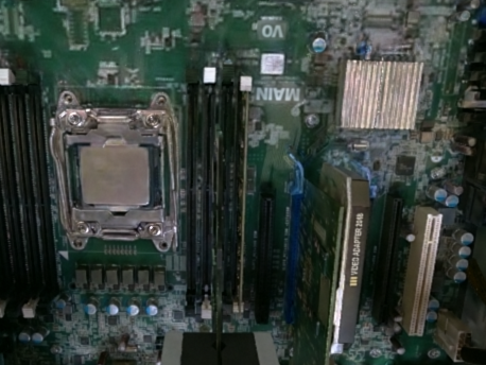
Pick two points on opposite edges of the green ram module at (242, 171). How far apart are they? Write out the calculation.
Actual size ~ 13.2 cm
Opposite edges: (238, 310), (245, 90)
Size in pixels = sqrt((245 - 238)**2 + (310 - 90)**2) = 220 px
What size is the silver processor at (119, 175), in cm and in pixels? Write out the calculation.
Actual size ~ 5.4 cm
Opposite edges: (75, 177), (161, 175)
Size in pixels = sqrt((161 - 75)**2 + (177 - 175)**2) = 86 px
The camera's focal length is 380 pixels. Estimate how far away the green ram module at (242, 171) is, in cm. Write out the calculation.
Distance from the camera = focal length * actual size / size in pixels = 380 * 13.2 / 220 = 22.8 cm
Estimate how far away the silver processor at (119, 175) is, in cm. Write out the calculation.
Distance from the camera = focal length * actual size / size in pixels = 380 * 5.4 / 86 = 23.9 cm
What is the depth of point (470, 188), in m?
0.235
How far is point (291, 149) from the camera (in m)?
0.239
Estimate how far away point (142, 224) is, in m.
0.244
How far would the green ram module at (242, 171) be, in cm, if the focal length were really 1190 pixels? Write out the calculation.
Distance from the camera = focal length * actual size / size in pixels = 1190 * 13.2 / 220 = 71.4 cm
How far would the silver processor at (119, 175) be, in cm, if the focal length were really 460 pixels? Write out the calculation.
Distance from the camera = focal length * actual size / size in pixels = 460 * 5.4 / 86 = 28.9 cm
